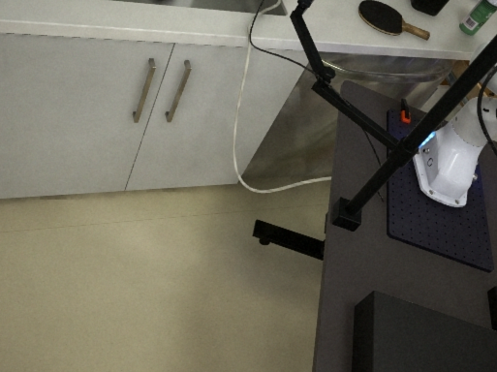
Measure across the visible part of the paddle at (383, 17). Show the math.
Real span ≈ 25.5 cm
Edges: (359, 5), (427, 39)
Apparent span = √((427 − 359)² + (39 − 5)²) = 76 px
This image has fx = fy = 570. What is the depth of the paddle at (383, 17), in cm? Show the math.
Depth = focal length × real span ÷ apparent span = 570 × 25.5 ÷ 76 = 191.2 cm
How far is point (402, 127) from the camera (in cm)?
168.3
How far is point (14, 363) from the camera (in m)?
1.664
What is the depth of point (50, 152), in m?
1.731
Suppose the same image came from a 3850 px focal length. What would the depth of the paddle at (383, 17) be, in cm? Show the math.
Depth = focal length × real span ÷ apparent span = 3850 × 25.5 ÷ 76 = 1291.8 cm
